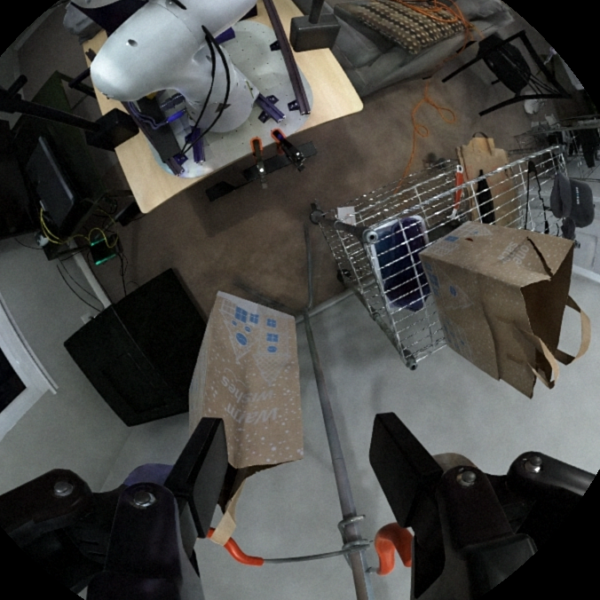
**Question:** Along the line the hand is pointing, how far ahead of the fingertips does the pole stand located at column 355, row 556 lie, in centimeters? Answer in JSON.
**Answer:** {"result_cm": 15.9}

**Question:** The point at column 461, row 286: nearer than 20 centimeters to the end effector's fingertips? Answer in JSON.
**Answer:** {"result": false}

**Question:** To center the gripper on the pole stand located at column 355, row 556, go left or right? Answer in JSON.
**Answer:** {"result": "right"}

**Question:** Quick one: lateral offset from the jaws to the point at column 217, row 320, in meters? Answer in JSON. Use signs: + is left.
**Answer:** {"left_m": 0.112}

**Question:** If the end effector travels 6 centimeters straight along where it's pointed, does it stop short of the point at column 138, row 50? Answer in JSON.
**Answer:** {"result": true}

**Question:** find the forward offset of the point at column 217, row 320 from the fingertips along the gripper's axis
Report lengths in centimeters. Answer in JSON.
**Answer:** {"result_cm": 33.4}

